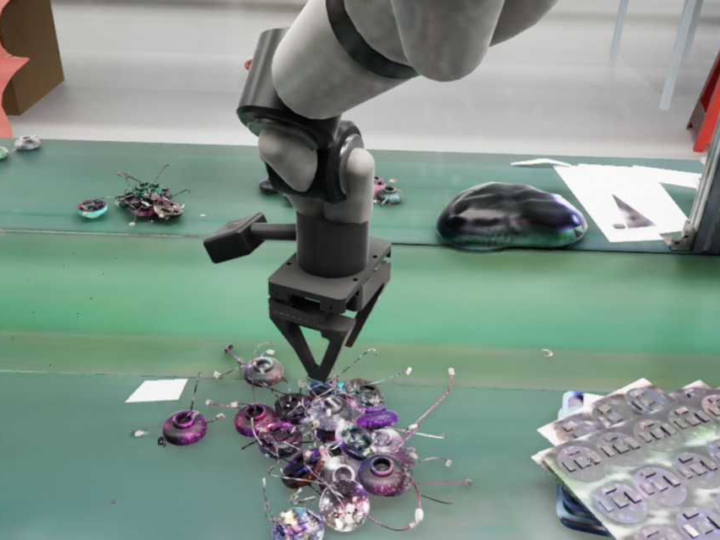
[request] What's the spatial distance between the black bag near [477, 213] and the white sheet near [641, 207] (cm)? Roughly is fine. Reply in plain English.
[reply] As the crow flies, the black bag near [477, 213] to the white sheet near [641, 207] is 31 cm.
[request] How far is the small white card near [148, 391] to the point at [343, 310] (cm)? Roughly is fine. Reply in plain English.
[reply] The Euclidean distance from the small white card near [148, 391] to the point at [343, 310] measures 31 cm.
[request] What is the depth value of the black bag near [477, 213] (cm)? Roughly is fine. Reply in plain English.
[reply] Looking through the camera, the black bag near [477, 213] is about 105 cm away.
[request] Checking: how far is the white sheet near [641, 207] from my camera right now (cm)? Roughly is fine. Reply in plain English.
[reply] The camera depth at the white sheet near [641, 207] is 117 cm.
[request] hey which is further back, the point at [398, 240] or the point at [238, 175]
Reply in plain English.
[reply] Comparing the point at [398, 240] with the point at [238, 175], the object at greater depth is the point at [238, 175].
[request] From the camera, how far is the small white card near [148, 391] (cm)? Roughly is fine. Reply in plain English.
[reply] From where the picture was taken, the small white card near [148, 391] is about 76 cm away.
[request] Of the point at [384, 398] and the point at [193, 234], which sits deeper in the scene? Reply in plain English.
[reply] Looking at the point at [384, 398] and the point at [193, 234], the one further back is the point at [193, 234].
